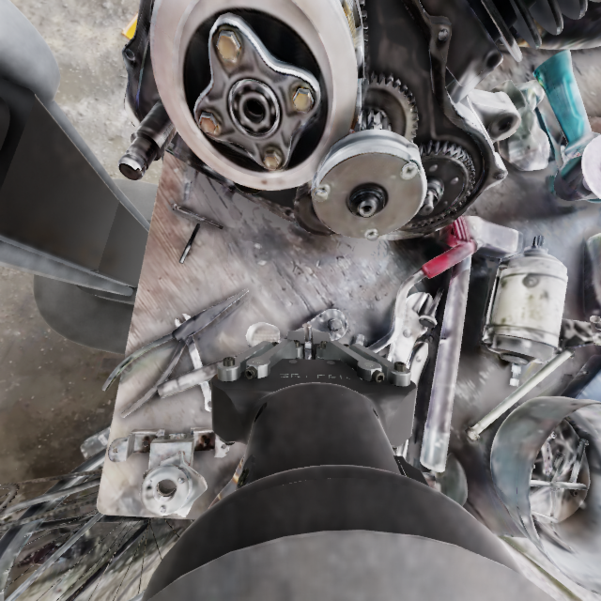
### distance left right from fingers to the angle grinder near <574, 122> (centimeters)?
35 centimeters right

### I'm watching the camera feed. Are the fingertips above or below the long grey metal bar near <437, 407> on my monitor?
Above

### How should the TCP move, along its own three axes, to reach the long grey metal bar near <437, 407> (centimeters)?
16 centimeters right; 12 centimeters down; 7 centimeters forward

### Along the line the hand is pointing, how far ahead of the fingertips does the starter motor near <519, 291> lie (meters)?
0.09 meters

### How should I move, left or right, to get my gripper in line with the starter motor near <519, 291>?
Right

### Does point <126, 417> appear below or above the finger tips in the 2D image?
Below

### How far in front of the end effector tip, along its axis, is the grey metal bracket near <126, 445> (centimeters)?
2 centimeters

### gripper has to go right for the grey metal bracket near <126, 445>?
No

